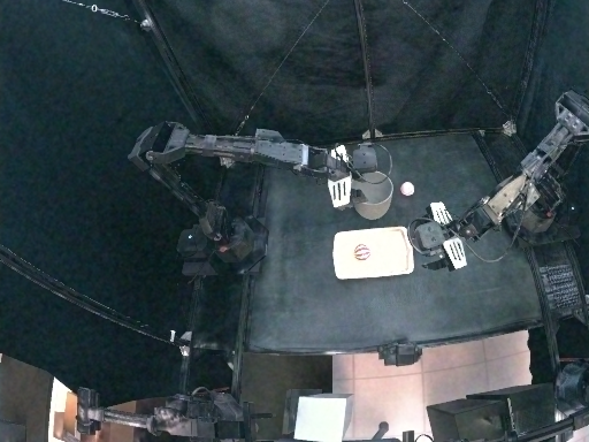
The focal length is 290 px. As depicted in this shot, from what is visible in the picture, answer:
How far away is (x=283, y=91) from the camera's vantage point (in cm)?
89.8

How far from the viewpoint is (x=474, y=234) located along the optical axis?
0.467m

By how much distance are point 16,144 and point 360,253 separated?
2.854 feet

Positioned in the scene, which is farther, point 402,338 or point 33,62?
point 402,338

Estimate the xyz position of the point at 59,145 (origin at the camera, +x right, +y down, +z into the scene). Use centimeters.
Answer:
(-54.8, -17.6, 49.4)

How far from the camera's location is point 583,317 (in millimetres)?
488

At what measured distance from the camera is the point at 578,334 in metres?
0.550

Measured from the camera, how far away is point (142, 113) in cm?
68.5

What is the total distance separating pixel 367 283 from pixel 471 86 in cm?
77.4

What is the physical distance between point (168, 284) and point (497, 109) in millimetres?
1346

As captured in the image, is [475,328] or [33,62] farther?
[475,328]

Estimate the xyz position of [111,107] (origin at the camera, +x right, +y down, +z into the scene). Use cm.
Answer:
(-47.6, -29.4, 59.8)

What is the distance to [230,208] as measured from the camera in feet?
3.322

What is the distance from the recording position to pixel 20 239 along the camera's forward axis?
1.141 ft

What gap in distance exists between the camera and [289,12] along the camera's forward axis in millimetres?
657

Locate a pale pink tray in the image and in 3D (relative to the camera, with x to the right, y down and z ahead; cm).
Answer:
(397, 250), at (29.1, 8.3, 77.1)

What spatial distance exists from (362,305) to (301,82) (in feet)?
2.357

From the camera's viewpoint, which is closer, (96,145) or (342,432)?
(96,145)
